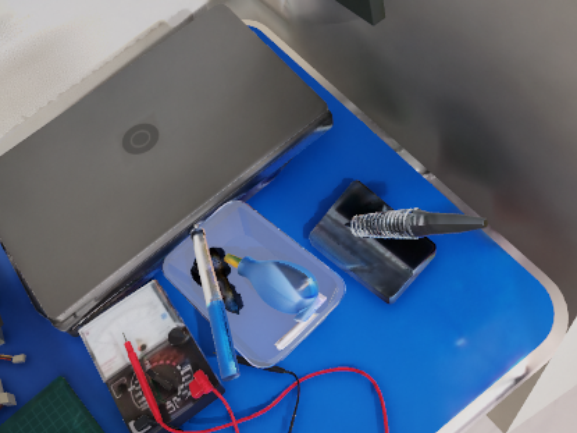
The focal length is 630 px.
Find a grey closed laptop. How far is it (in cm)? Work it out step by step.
Location: (84, 171)
Edges: (12, 259), (276, 55)
Span in pixels = sqrt((276 - 12)**2 + (259 - 55)**2) = 334 px
Real span ~ 38.7 cm
Distance from the camera = focal length * real span / span in pixels = 630 * 38.7 / 334 = 73.0 cm
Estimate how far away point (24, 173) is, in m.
0.761
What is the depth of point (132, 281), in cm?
69.1
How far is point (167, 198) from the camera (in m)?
0.693
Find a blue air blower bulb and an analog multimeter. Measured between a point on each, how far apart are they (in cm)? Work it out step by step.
Blue air blower bulb: at (299, 287), depth ~ 61.2 cm
Analog multimeter: at (170, 390), depth ~ 60.5 cm
Offset across the image ~ 15.9 cm
Depth offset = 61.2 - 60.5 = 0.7 cm
Total distance = sqrt(offset across the image**2 + depth offset**2) = sqrt(15.9**2 + 0.7**2) = 15.9 cm
